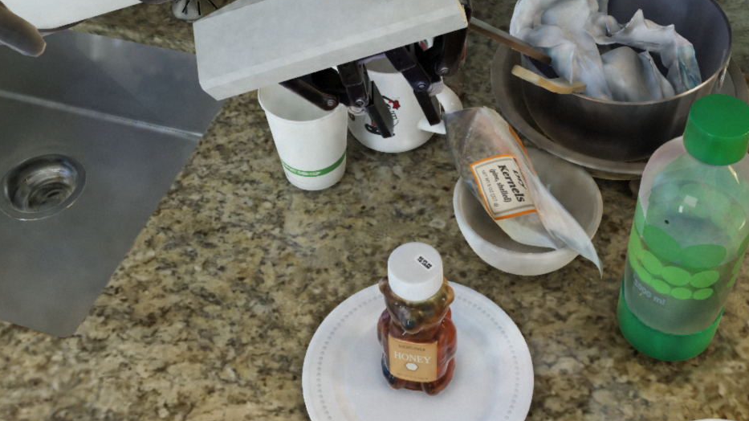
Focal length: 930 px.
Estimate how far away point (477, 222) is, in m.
0.858
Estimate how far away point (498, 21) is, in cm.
106.7
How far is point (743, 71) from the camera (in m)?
1.008
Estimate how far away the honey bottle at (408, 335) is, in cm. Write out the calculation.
Physical span ≈ 6.3 cm
Edge pixels: (377, 335), (457, 336)
Span in pixels = √((457 − 377)² + (336 − 335)²) = 80 px
Distance = focal length × physical span ÷ span in pixels = 930 × 6.3 ÷ 80 = 73.2 cm
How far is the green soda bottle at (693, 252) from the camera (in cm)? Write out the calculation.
Physical span ≈ 8.2 cm
Edge pixels: (629, 236), (740, 265)
Span in pixels = √((740 − 629)² + (265 − 236)²) = 115 px
Distance = focal length × physical span ÷ span in pixels = 930 × 8.2 ÷ 115 = 66.3 cm
